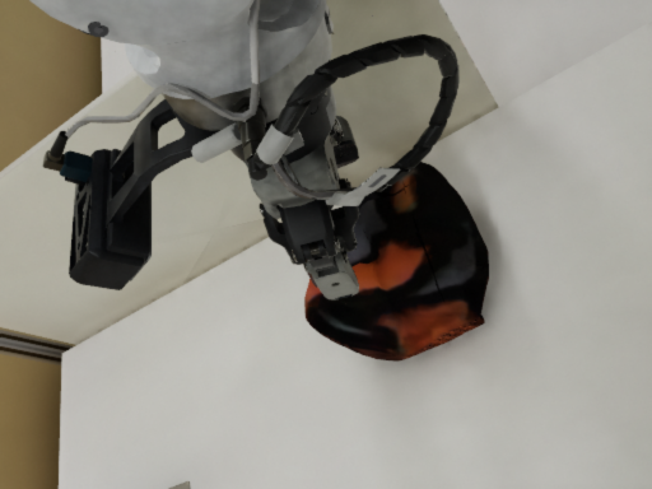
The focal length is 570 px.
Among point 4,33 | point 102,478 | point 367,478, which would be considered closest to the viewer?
point 367,478

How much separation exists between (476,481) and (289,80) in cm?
29.9

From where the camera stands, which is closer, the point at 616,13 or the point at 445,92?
the point at 445,92

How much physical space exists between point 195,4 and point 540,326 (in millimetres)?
322

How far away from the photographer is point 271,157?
0.634 feet

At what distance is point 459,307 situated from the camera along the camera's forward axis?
0.373 metres

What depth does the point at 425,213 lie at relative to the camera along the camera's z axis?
1.299 ft

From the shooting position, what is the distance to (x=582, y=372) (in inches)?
14.59

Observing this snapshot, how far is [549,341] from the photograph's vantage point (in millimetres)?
388

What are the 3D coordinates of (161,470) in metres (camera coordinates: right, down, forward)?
(-0.154, 0.212, 0.538)

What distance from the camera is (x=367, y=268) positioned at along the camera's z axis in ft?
1.308

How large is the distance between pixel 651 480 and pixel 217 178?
1.234ft

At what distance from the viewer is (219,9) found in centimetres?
16.4

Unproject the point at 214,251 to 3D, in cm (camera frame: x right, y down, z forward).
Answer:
(-11.4, 0.7, 59.0)

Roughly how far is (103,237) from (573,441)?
303 mm

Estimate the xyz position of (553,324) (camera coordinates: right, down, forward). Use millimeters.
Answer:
(154, 54, 391)

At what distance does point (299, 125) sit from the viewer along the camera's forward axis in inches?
9.75

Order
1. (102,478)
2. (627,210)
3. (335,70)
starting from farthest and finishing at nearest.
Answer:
(102,478), (627,210), (335,70)

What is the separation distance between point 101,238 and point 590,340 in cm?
30.4

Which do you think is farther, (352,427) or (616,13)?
(616,13)

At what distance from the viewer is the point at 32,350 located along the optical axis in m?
0.690

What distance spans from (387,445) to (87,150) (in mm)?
313

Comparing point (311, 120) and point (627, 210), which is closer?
point (311, 120)
